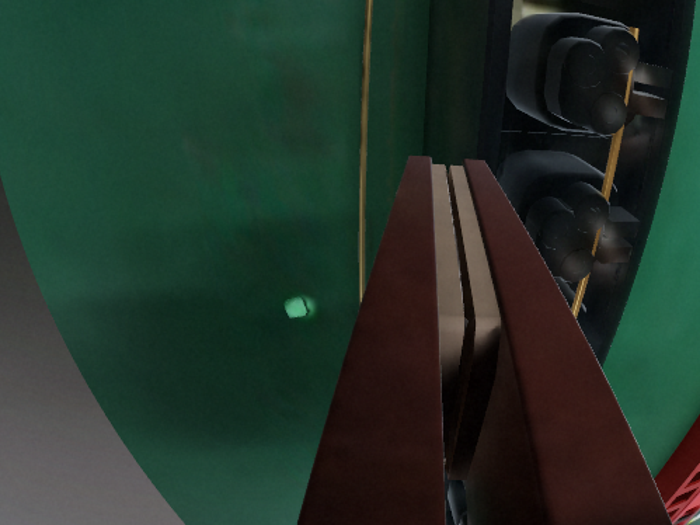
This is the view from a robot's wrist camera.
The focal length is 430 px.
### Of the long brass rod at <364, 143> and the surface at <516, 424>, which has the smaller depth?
surface at <516, 424>

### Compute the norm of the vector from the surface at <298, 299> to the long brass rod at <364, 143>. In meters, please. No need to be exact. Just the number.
0.07

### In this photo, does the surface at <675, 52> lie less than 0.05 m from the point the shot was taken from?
no

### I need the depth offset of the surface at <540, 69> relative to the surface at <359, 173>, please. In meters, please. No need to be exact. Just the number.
-0.07

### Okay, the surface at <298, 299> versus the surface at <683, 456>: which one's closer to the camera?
surface at <298, 299>

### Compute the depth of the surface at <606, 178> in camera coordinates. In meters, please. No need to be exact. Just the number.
0.09

